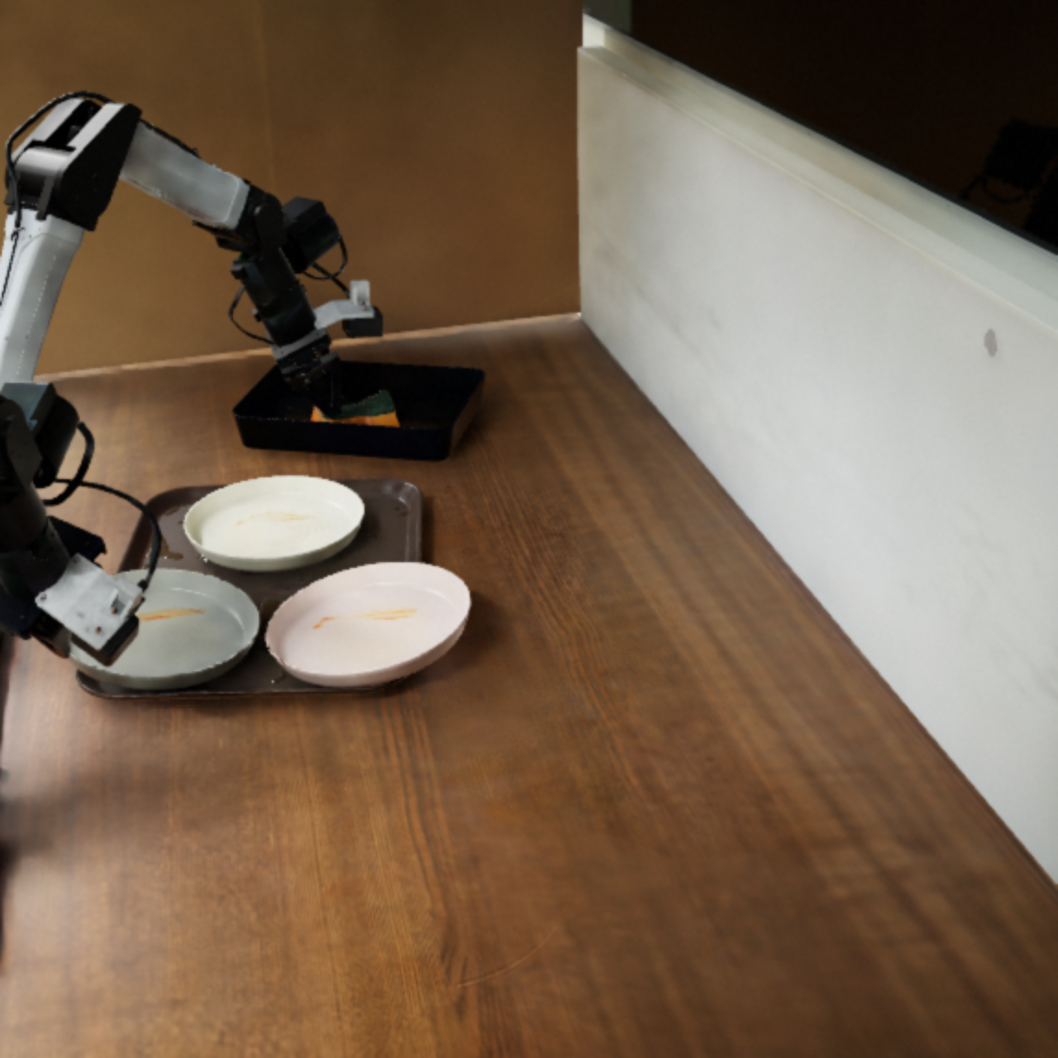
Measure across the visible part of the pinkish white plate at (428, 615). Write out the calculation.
Real size ≈ 18.4 cm
Edge pixels: (268, 650), (469, 600)
Size in the image = √((469 - 268)² + (650 - 600)²) = 207 px
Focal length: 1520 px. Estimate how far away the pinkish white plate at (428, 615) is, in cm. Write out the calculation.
Depth = focal length · real size / size in the image = 1520 · 18.4 / 207 = 135.1 cm
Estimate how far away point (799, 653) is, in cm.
129.8
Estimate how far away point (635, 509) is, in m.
1.558
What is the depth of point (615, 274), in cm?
188.9
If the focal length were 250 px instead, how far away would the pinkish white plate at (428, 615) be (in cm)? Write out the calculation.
Depth = focal length · real size / size in the image = 250 · 18.4 / 207 = 22.2 cm
